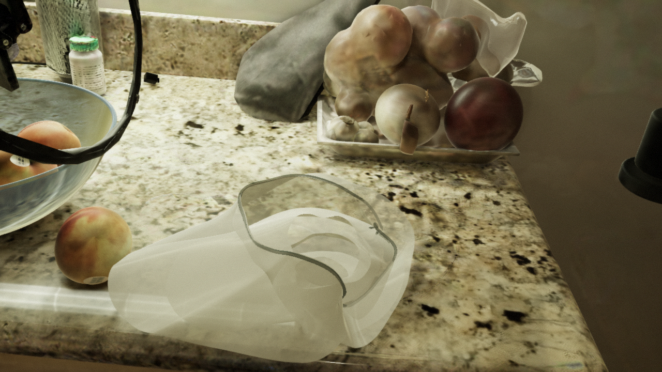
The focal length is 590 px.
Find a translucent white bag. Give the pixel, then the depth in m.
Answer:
[271,290], 0.460 m

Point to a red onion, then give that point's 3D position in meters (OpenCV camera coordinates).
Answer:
(494,114), at (0.211, -0.092, 0.764)

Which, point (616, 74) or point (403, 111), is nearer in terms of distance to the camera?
point (403, 111)

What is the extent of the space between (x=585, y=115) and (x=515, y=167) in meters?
0.154

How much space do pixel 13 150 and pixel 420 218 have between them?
0.477 metres

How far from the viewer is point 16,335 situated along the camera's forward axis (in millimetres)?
489

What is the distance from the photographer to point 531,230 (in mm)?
682

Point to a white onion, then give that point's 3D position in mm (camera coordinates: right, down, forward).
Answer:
[414,106], at (108, -103, 769)

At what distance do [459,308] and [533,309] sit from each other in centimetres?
7.2

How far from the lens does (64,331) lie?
0.492 meters

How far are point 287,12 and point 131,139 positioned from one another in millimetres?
359

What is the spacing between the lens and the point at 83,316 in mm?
507

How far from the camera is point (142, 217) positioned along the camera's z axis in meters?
0.646

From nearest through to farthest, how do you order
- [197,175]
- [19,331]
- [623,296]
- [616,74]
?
1. [19,331]
2. [197,175]
3. [616,74]
4. [623,296]

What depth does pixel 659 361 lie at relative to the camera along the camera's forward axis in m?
1.350

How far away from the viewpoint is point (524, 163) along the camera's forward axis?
1118 millimetres

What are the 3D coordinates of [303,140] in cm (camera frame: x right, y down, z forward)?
(-3.9, -6.5, 84.5)

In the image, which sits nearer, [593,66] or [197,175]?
[197,175]

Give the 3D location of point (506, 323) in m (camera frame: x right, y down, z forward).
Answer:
(0.160, 0.125, 0.540)

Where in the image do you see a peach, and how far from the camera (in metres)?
(103, 241), 0.518 metres

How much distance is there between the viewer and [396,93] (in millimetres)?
781
